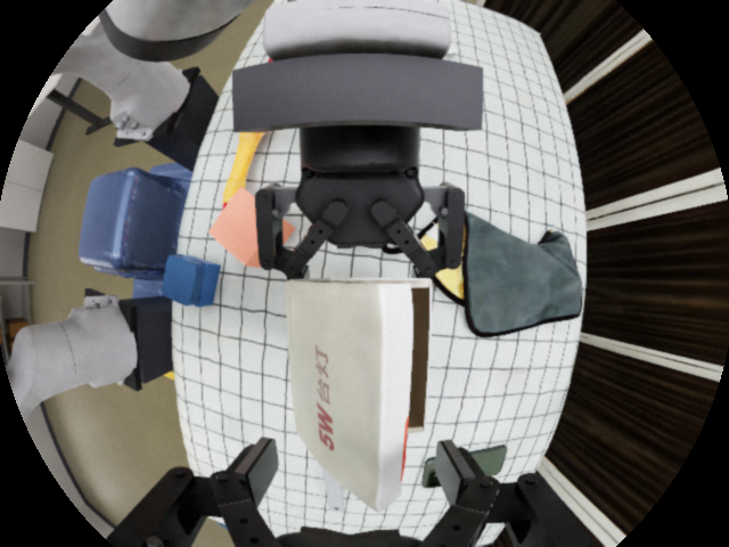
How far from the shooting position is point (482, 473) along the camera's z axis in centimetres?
7.8

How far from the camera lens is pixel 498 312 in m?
0.32

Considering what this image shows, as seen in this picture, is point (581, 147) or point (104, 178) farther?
point (581, 147)

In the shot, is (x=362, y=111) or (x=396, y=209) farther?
(x=396, y=209)

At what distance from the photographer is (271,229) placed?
0.16m

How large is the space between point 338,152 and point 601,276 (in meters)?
0.87

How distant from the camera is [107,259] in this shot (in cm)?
30.8

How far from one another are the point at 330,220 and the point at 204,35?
154mm

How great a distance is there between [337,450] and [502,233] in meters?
0.33

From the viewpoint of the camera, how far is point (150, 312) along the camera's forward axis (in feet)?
1.22

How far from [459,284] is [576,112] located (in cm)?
79.8

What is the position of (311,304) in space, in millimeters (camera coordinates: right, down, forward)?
(-23, 14, 109)

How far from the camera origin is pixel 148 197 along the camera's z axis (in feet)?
1.22

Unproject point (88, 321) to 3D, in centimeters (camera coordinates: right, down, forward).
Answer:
(-45.8, 8.0, 24.0)

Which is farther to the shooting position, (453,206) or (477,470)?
(453,206)

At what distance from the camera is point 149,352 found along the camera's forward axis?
0.36 m

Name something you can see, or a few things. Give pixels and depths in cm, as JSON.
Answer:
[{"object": "small blue block", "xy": [191, 271], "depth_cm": 27.7}, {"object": "white lamp box", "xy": [357, 407], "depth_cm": 8.5}]

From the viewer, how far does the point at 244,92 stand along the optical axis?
0.07 m
